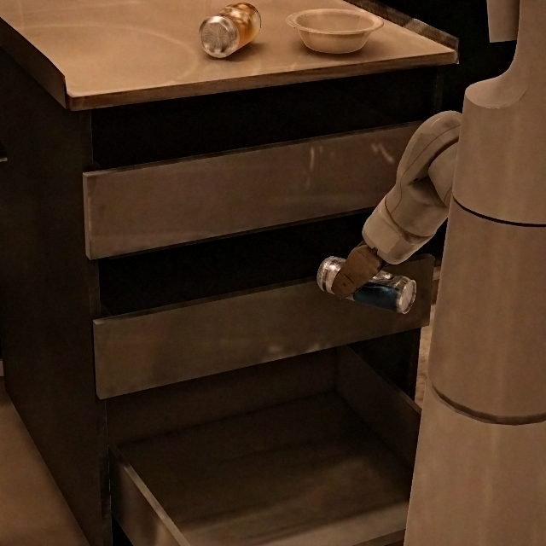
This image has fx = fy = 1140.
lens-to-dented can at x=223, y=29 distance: 5.3 feet
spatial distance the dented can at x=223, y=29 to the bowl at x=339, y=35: 0.6 feet
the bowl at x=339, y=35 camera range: 5.4 feet
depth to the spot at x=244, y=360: 5.8 feet
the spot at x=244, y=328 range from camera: 5.7 feet
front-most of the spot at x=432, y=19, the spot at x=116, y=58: the spot at x=116, y=58
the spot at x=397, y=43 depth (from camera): 5.7 feet
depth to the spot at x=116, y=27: 5.9 feet
